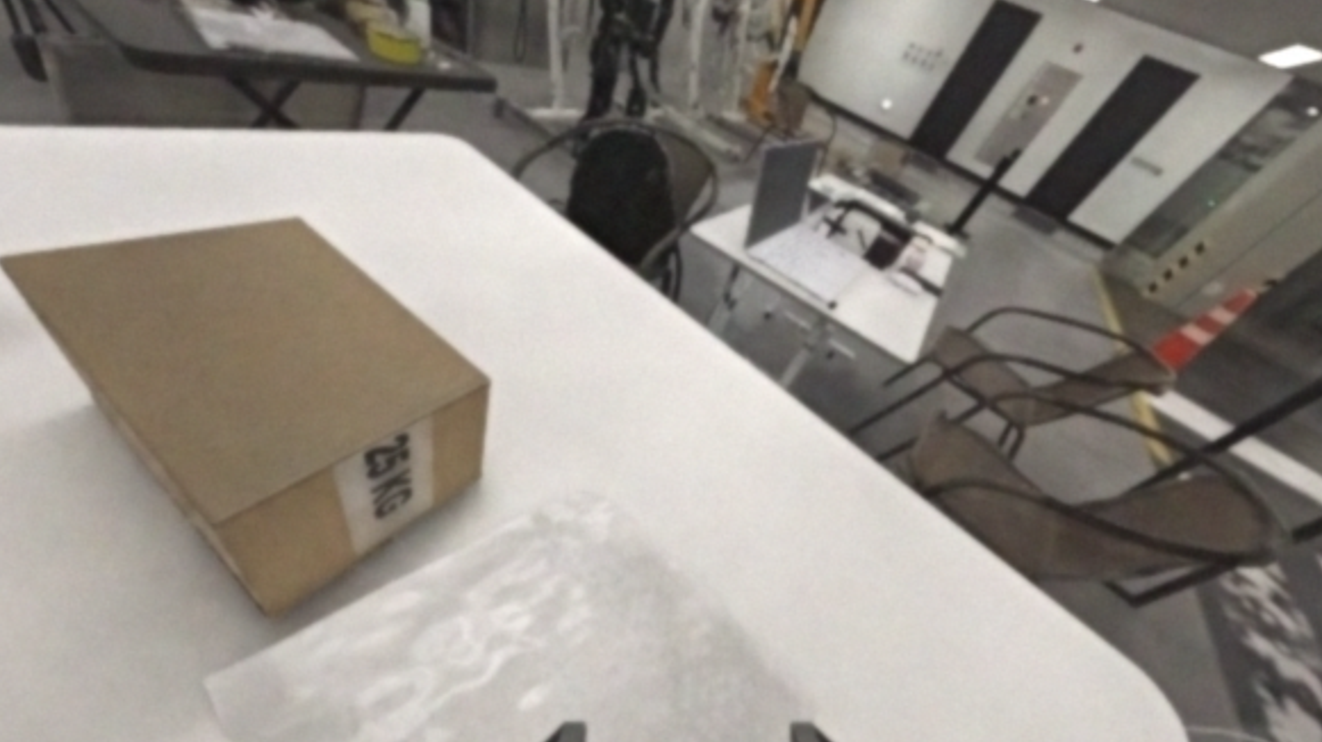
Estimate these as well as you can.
max dimension of the brown cardboard box at x=344, y=454 ... 23.7 cm
distance from camera to the chair at x=1154, y=529 ... 103.6 cm
the brown cardboard box at x=344, y=454/the laptop closer to camera ... The brown cardboard box
distance between the brown cardboard box at x=344, y=454 and the laptop at x=781, y=240 ... 114.7 cm
